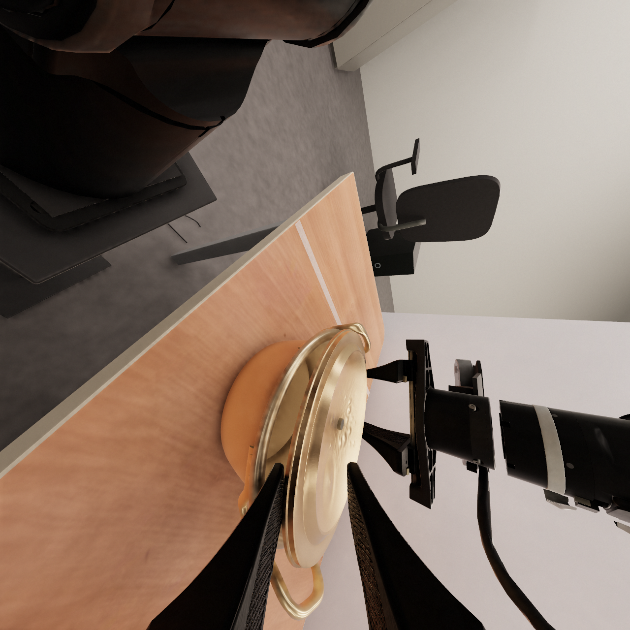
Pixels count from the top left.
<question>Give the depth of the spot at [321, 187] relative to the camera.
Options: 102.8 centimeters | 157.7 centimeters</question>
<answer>157.7 centimeters</answer>
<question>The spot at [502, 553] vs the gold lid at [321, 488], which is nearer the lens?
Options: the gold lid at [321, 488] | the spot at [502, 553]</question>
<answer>the gold lid at [321, 488]</answer>
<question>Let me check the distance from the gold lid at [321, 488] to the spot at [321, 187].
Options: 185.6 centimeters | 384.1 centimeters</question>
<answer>185.6 centimeters</answer>
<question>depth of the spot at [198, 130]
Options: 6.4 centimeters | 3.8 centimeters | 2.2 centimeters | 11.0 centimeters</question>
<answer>6.4 centimeters</answer>
